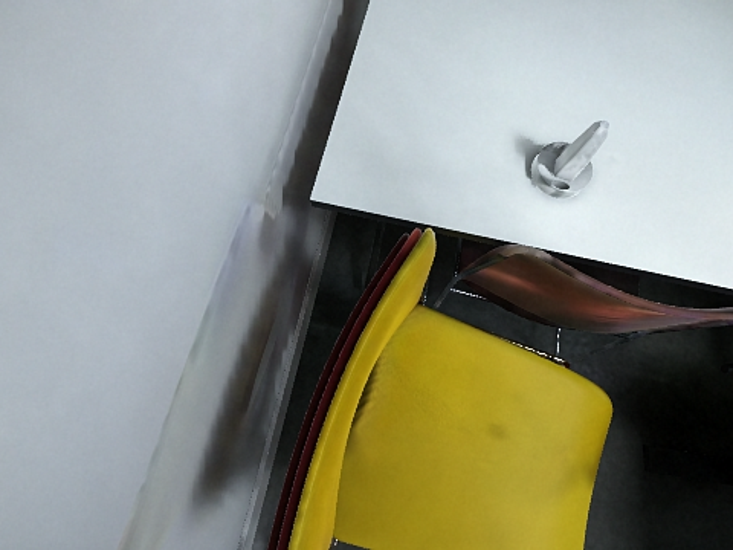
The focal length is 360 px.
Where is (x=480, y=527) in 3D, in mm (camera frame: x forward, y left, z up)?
(664, -212, -469)

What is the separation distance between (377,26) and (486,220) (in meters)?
0.442

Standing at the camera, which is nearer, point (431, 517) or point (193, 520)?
point (193, 520)

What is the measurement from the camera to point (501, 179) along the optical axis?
604 millimetres

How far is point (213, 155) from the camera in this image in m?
0.413

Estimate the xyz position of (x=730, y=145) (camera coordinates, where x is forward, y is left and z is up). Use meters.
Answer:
(0.640, -0.659, 0.234)

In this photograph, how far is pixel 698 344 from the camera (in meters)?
1.281

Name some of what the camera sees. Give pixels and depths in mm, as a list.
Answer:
- white holder [570, 165]: 554 mm
- yellow chair [449, 474]: 702 mm
- reddish-brown chair [533, 272]: 590 mm

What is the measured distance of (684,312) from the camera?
491 mm

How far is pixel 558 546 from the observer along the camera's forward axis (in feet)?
2.159

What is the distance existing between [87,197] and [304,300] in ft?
2.936

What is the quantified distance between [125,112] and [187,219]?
0.130 metres

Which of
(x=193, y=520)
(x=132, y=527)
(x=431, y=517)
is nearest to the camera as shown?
(x=132, y=527)

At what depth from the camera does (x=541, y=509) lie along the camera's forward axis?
2.224ft

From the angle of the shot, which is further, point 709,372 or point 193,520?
point 709,372

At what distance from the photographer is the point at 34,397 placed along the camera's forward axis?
0.812 ft

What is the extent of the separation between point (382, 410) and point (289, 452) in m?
0.555

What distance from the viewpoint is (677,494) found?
1139mm
